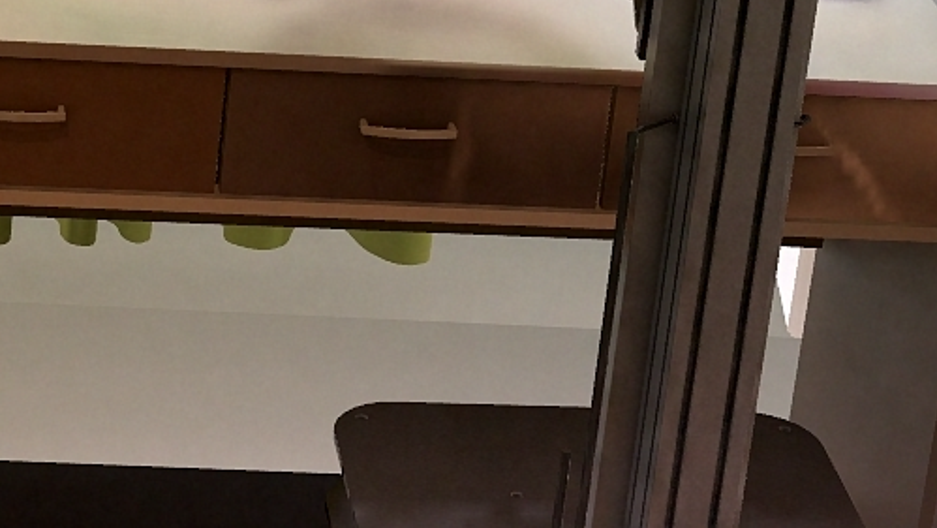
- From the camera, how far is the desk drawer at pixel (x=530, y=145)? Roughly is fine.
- 12 ft.
